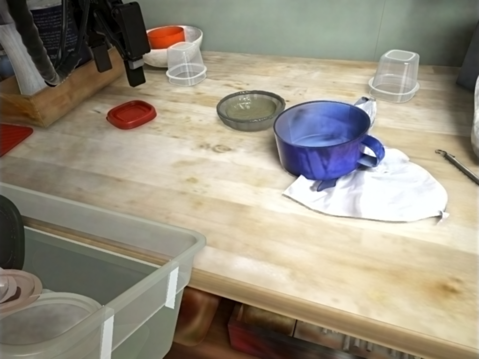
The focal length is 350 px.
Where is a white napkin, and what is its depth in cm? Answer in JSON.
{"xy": [403, 184], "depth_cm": 37.5}
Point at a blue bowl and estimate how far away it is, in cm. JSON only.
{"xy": [320, 131], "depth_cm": 46.4}
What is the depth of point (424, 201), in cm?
34.8
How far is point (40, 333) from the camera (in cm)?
31.2
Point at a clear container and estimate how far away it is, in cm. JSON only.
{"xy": [402, 67], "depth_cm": 50.2}
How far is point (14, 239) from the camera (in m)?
0.383
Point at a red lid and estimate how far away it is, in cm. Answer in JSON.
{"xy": [123, 113], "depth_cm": 55.3}
